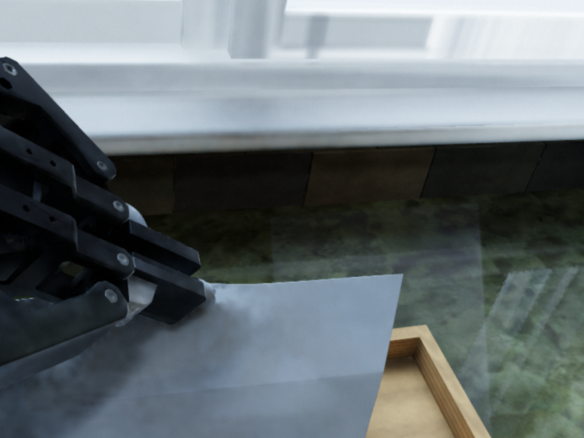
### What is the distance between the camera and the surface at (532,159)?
about 508 mm

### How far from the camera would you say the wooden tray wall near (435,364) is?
about 336 mm

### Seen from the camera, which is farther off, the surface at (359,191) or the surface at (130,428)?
the surface at (359,191)

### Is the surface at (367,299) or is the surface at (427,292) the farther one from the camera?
the surface at (427,292)

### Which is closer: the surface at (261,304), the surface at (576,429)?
the surface at (261,304)

